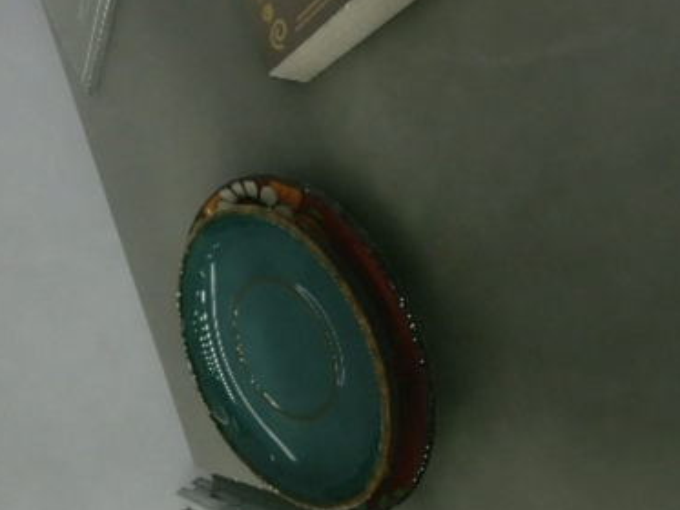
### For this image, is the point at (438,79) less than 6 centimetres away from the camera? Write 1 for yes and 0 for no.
0

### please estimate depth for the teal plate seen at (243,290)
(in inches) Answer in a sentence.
In this image, the depth of the teal plate seen at (243,290) is roughly 7.6 inches.

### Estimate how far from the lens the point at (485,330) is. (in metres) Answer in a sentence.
The distance from the camera to the point at (485,330) is 0.137 metres.

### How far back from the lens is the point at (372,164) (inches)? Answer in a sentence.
The distance between the lens and the point at (372,164) is 5.9 inches.

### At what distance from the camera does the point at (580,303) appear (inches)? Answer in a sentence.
In camera coordinates, the point at (580,303) has a depth of 4.7 inches.

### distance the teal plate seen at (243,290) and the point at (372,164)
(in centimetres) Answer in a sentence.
The actual distance between the teal plate seen at (243,290) and the point at (372,164) is close to 9.0 centimetres.

